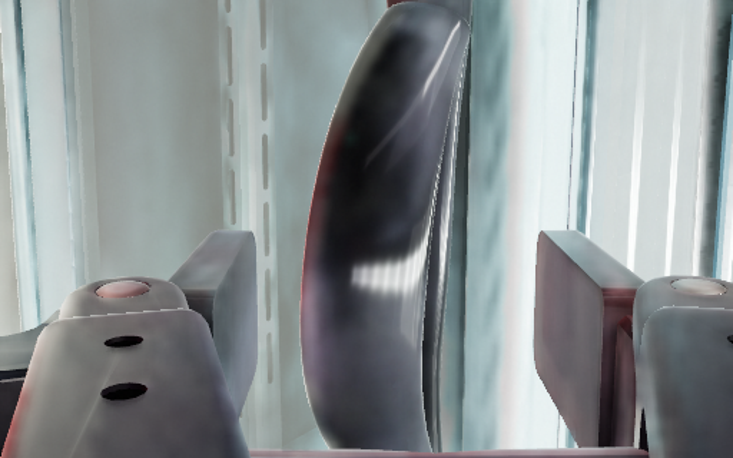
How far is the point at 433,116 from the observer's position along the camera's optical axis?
146mm

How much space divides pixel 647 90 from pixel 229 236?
159mm

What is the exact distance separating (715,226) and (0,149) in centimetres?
25.2

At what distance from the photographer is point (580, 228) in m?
0.181

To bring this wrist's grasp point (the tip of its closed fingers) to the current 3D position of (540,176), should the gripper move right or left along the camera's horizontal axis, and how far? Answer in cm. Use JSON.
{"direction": "right", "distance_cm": 2.9}

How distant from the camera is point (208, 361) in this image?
0.052m

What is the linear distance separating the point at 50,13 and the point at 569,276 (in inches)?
7.31

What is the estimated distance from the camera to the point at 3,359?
0.079 m

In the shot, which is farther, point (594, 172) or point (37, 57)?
point (37, 57)

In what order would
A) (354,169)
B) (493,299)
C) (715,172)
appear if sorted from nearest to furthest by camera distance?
1. (354,169)
2. (493,299)
3. (715,172)

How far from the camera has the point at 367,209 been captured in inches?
5.67

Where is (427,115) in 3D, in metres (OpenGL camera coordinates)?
(0.011, 0.020, -0.146)

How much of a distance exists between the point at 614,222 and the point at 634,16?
56 millimetres

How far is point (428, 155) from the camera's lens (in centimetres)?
14.6

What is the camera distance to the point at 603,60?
0.176m

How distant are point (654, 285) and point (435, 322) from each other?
84 mm

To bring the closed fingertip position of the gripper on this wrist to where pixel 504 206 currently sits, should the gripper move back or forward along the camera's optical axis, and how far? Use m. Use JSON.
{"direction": "forward", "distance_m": 0.034}

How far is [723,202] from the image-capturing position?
29.5 cm

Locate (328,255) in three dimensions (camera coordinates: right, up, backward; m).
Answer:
(-0.007, -0.005, -0.145)

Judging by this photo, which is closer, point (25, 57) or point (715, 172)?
point (25, 57)

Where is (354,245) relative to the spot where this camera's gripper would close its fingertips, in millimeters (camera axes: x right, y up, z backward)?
(-7, 7, -13)

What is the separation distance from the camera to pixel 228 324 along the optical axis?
0.102 m

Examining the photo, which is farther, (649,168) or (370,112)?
(649,168)

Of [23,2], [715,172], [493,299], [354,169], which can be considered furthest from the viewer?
[715,172]

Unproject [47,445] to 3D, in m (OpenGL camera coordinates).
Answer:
(-0.015, -0.010, -0.040)

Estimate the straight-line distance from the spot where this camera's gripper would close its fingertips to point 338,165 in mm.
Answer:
27

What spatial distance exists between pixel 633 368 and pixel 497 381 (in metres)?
0.088
